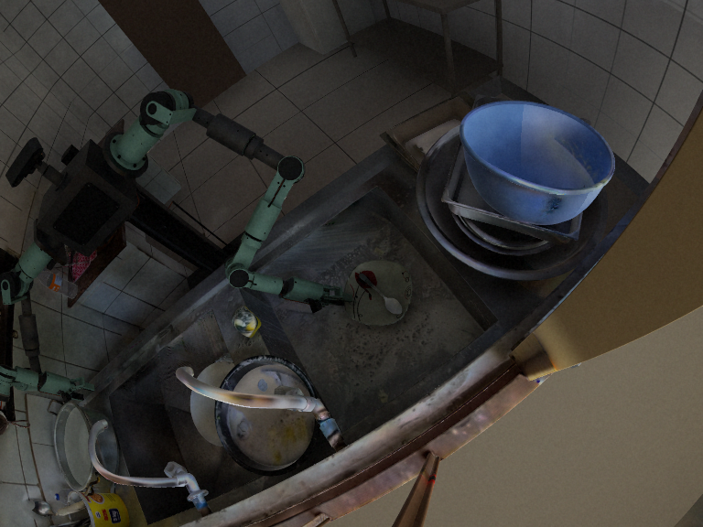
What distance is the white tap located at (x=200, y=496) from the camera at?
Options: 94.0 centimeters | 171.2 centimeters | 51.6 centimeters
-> 51.6 centimeters
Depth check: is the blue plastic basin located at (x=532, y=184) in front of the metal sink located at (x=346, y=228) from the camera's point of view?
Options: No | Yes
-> Yes
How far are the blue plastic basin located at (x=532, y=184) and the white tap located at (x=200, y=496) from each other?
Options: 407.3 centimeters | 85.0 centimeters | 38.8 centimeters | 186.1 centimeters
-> 85.0 centimeters
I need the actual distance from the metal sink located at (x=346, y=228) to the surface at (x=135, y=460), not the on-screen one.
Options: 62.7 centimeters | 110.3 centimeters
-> 110.3 centimeters
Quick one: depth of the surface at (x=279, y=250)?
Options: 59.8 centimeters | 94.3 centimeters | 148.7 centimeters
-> 94.3 centimeters
